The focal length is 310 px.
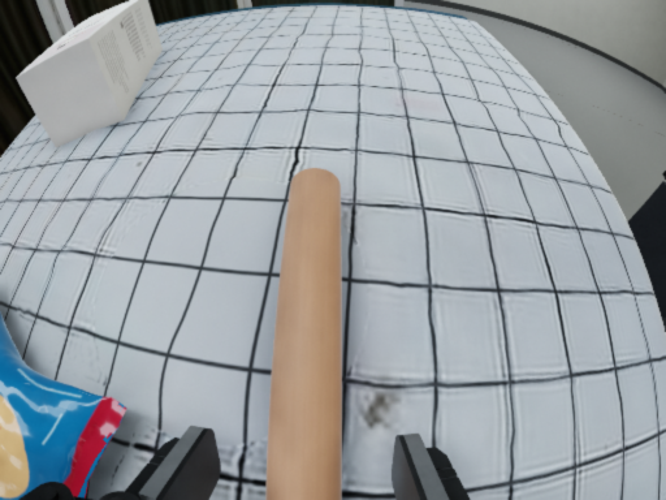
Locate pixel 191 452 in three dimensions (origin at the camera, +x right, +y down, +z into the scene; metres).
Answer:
(-0.039, 0.056, 0.068)

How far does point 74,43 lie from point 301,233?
265mm

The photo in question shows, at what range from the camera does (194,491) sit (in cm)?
6.4

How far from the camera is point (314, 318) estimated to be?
0.110m

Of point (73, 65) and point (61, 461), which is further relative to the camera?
point (73, 65)

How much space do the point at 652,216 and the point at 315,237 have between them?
40.0cm

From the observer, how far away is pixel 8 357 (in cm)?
8.5

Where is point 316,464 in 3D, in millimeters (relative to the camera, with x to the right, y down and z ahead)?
(-5, 67, 83)

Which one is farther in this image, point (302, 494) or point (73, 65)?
point (73, 65)

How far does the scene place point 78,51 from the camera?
163mm

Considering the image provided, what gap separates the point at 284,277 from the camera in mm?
123

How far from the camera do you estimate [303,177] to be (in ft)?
0.486

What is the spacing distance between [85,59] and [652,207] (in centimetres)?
60.4

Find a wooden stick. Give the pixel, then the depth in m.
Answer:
(311, 382), 0.097 m

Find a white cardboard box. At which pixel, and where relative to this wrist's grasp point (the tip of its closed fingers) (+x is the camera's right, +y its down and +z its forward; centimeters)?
(104, 43), offset (-19.6, -25.2, 10.2)

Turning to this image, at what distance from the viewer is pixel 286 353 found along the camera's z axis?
0.340 feet

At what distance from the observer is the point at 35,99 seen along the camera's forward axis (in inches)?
6.87
